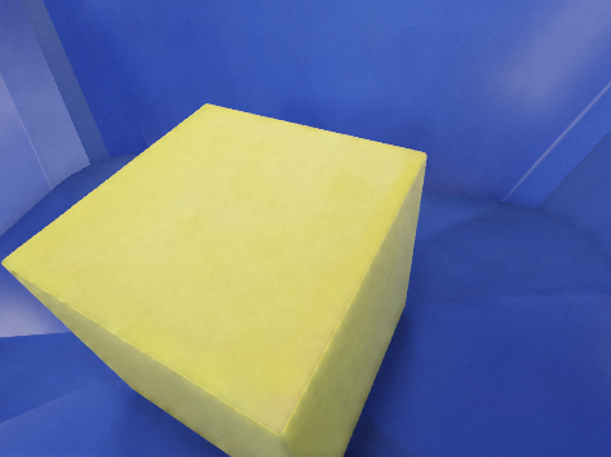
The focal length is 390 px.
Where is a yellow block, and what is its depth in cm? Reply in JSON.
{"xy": [270, 274], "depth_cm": 6.1}
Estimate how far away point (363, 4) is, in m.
0.15
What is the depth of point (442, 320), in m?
0.11
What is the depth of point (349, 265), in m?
0.06
